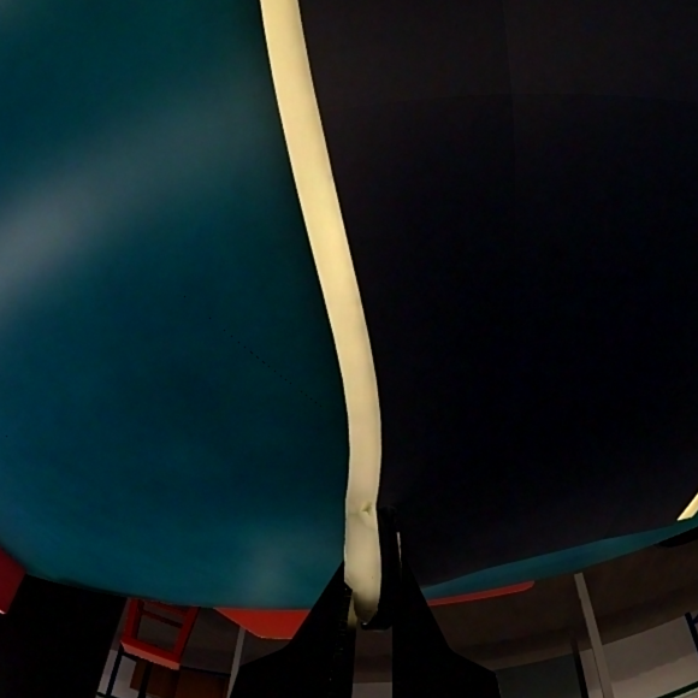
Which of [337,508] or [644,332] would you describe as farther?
[337,508]

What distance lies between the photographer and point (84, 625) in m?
0.28

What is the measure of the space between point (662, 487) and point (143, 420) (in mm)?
122

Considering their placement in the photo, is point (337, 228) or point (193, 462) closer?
point (337, 228)

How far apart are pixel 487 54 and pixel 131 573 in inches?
7.57

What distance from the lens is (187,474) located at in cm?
9.6

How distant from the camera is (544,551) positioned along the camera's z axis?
9.7cm

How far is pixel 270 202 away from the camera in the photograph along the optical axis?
0.188 feet

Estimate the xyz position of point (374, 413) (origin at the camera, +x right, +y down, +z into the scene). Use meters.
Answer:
(0.004, 0.009, 0.062)

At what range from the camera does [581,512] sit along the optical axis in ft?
0.28

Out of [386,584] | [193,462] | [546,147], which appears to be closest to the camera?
[546,147]

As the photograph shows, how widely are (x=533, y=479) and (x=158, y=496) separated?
0.09 metres

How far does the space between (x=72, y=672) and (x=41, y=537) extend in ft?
0.79

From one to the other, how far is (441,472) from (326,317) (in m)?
0.03

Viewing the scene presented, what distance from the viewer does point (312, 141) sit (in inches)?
1.64

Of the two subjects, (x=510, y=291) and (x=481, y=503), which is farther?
(x=481, y=503)

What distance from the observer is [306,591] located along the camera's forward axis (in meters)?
0.13

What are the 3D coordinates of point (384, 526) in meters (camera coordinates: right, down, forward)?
(0.005, 0.028, 0.065)

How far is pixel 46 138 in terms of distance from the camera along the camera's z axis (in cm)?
5.3

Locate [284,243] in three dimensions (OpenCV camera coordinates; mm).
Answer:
(-10, -15, 61)

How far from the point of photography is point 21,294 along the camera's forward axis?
0.233 ft

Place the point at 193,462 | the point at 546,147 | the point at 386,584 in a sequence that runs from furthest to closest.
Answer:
the point at 193,462 > the point at 386,584 > the point at 546,147

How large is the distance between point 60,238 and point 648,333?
0.330 feet
